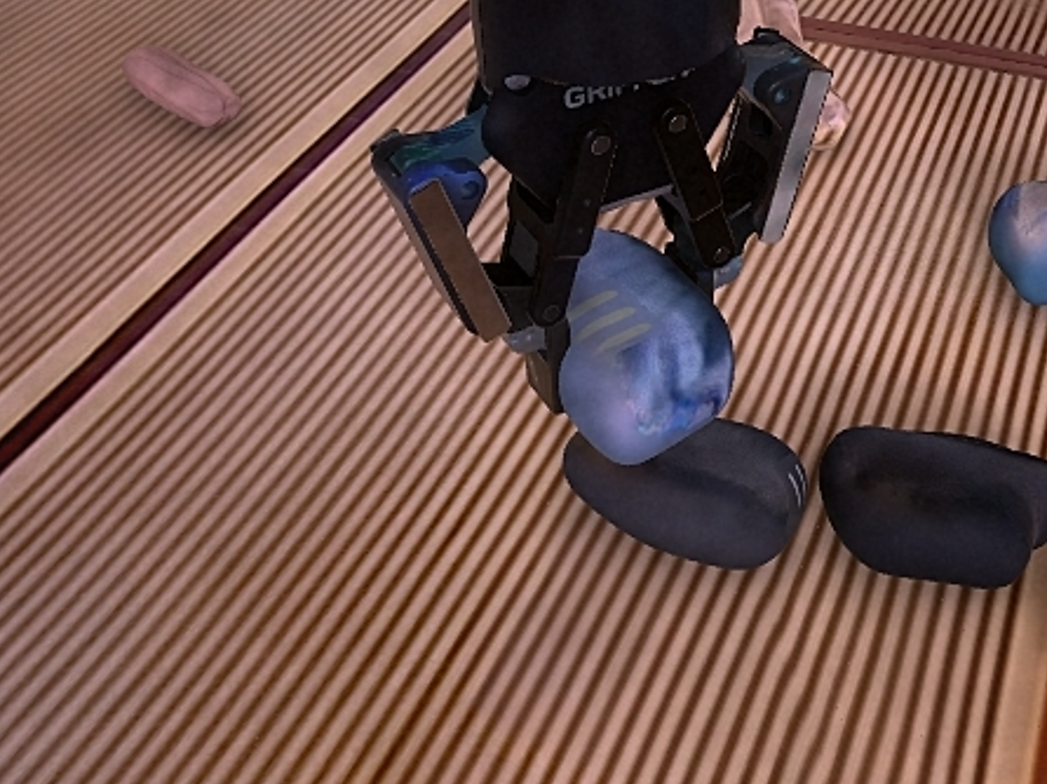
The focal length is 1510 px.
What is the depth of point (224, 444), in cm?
57.9
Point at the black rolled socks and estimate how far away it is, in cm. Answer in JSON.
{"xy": [921, 498], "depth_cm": 51.0}
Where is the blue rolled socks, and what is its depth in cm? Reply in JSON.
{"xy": [681, 360], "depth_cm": 45.1}
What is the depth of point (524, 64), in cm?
39.4
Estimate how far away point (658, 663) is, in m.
0.496
